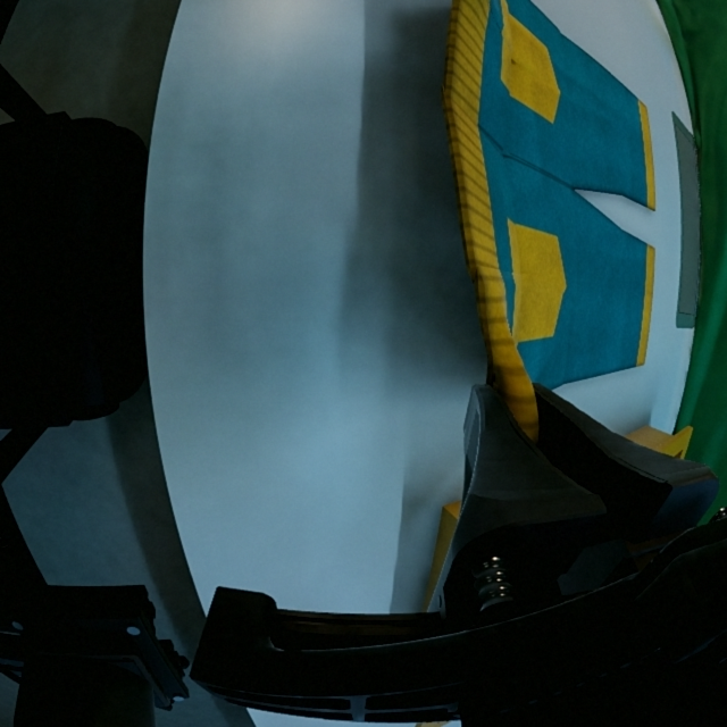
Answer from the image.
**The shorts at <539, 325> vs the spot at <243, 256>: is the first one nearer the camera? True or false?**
False.

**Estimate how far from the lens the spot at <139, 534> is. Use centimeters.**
85.7 centimeters.

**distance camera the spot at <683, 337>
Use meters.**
0.372 meters.

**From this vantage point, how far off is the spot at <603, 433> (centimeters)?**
8.1 centimeters.

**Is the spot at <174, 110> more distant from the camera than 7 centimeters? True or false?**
True.

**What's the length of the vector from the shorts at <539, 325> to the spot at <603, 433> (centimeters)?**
14.0 centimeters.

